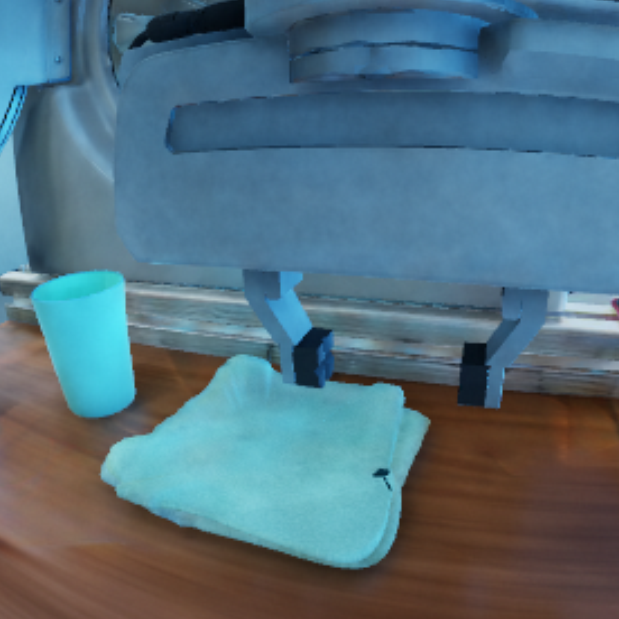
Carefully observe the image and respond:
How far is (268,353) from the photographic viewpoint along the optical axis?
0.289 m

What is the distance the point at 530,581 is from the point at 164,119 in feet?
0.626

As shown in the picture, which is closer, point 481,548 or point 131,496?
point 481,548

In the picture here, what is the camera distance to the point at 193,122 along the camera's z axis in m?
0.151

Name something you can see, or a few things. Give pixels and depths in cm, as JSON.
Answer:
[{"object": "turquoise cup", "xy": [95, 324], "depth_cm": 22.2}, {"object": "turquoise folded towel", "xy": [254, 469], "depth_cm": 18.6}]

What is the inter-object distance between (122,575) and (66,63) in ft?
1.028

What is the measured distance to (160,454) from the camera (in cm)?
19.7

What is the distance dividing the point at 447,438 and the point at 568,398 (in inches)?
2.99

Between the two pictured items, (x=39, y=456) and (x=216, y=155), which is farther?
(x=39, y=456)

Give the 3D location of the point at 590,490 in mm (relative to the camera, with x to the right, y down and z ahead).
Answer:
(110, 73, 168)

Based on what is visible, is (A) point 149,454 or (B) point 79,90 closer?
(A) point 149,454

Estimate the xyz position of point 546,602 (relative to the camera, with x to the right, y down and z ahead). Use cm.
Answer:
(7.1, 9.2, 12.4)

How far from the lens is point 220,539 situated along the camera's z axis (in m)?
0.164

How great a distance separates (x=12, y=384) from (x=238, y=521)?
19.8 centimetres

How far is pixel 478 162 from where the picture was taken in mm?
123

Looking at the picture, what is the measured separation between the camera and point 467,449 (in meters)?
0.204

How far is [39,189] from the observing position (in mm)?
322

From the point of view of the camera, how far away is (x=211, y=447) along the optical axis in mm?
200
